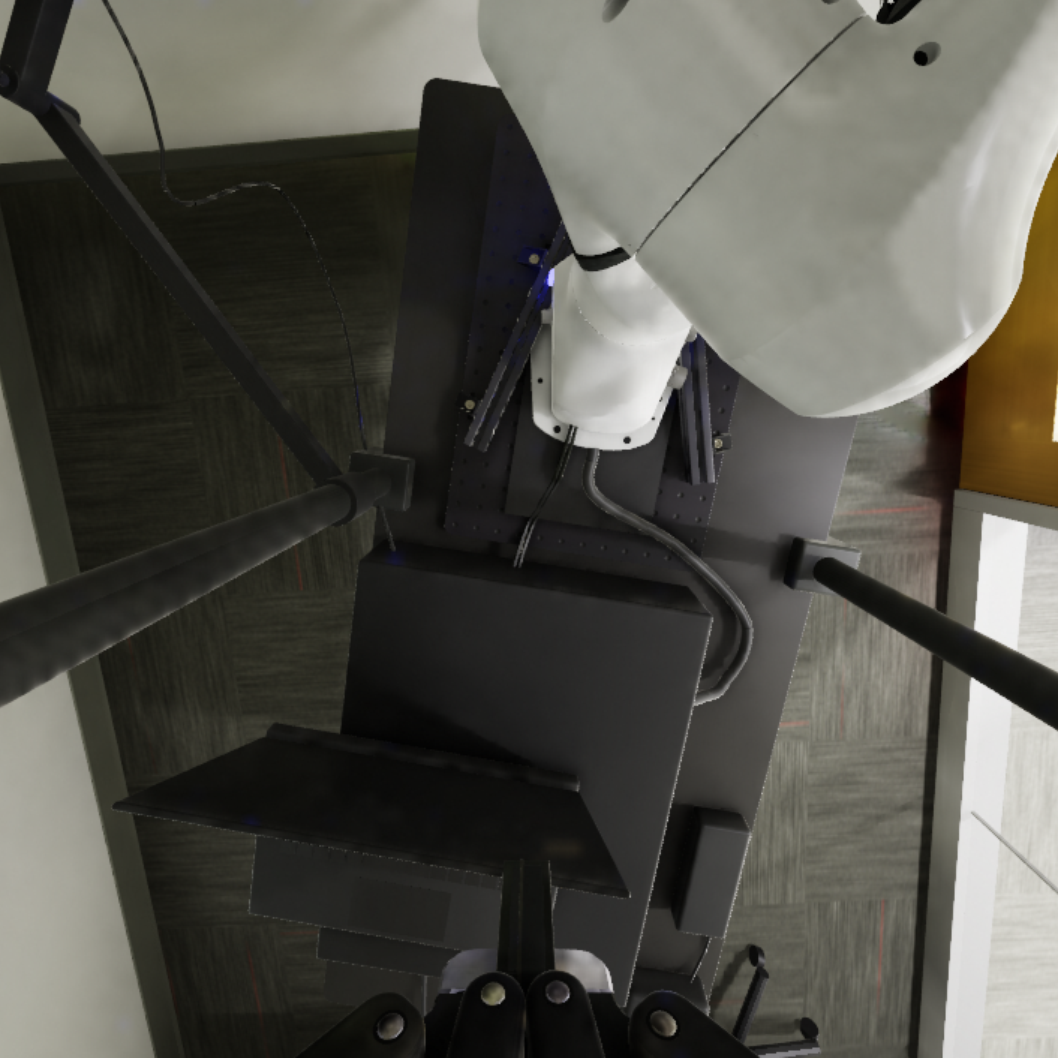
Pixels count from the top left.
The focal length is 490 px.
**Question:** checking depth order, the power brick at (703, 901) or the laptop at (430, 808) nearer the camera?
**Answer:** the laptop

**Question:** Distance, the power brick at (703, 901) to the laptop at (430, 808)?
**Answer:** 46 centimetres

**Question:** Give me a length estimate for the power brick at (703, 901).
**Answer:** 16 centimetres

